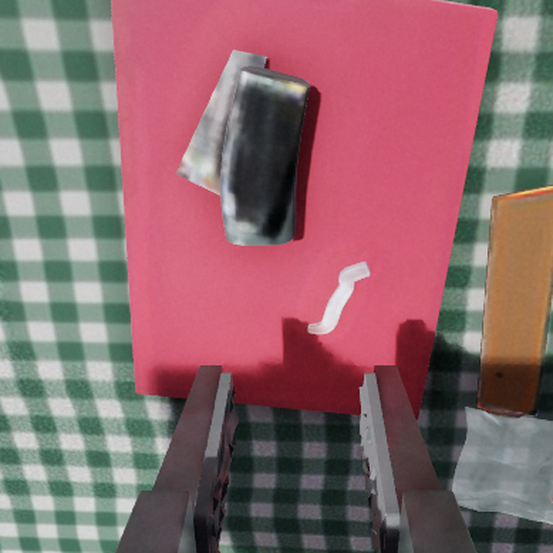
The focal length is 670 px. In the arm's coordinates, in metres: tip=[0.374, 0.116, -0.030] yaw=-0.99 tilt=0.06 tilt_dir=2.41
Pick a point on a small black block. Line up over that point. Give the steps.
Small black block: pixel (253, 113)
Spot straight below the gripper: (312, 272)
Gap right in the image ≈ -0.014 m
Gap up in the image ≈ 0.048 m
Image right, in the arm's axes = (cos(yaw), sin(yaw)) = (cos(-0.99), sin(-0.99)) = (0.549, -0.836)
Image up, in the arm's axes = (-sin(yaw), cos(yaw)) = (0.836, 0.549)
Move = gap right * image right + gap up * image up = -0.014 * (0.549, -0.836) + 0.048 * (0.836, 0.549) = (0.032, 0.038) m
Target = tip + move = (0.374, 0.116) + (0.032, 0.038) = (0.406, 0.154) m
Length of the move = sqrt(0.032^2 + 0.038^2) = 0.050 m
Lined up already (within 0.02 m)? 0.050 >= 0.02, so no
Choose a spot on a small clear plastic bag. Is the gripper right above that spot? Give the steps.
Small clear plastic bag: pixel (533, 458)
Spot straight below the gripper: (312, 272)
Gap right in the image ≈ 0.070 m
Gap up in the image ≈ -0.064 m
Image right, in the arm's axes = (cos(yaw), sin(yaw)) = (cos(-0.99), sin(-0.99)) = (0.549, -0.836)
Image up, in the arm's axes = (-sin(yaw), cos(yaw)) = (0.836, 0.549)
Move = gap right * image right + gap up * image up = 0.070 * (0.549, -0.836) + (-0.064) * (0.836, 0.549) = (-0.015, -0.094) m
Target = tip + move = (0.374, 0.116) + (-0.015, -0.094) = (0.359, 0.022) m
Length of the move = sqrt((-0.015)^2 + (-0.094)^2) = 0.095 m
Lined up (within 0.02 m)? 0.095 >= 0.02, so no
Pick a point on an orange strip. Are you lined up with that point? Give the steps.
Orange strip: pixel (511, 384)
Spot straight below the gripper: (312, 272)
Gap right in the image ≈ 0.061 m
Gap up in the image ≈ -0.039 m
Image right, in the arm's axes = (cos(yaw), sin(yaw)) = (cos(-0.99), sin(-0.99)) = (0.549, -0.836)
Image up, in the arm's axes = (-sin(yaw), cos(yaw)) = (0.836, 0.549)
Move = gap right * image right + gap up * image up = 0.061 * (0.549, -0.836) + (-0.039) * (0.836, 0.549) = (0.001, -0.072) m
Target = tip + move = (0.374, 0.116) + (0.001, -0.072) = (0.375, 0.044) m
Length of the move = sqrt(0.001^2 + (-0.072)^2) = 0.072 m
Lined up (within 0.02 m)? 0.072 >= 0.02, so no
